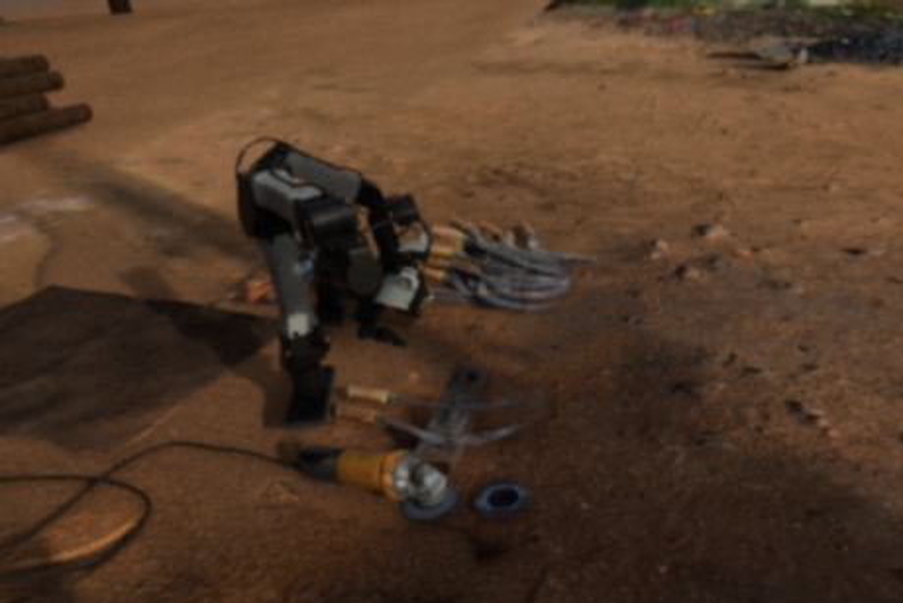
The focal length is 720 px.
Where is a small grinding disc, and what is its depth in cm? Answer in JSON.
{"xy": [519, 499], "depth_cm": 117.4}
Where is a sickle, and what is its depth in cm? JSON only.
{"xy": [350, 393], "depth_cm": 150.9}
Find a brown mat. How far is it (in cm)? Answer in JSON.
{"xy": [91, 393], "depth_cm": 160.8}
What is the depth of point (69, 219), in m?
2.997
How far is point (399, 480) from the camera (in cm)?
116.6
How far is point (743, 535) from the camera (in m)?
1.051
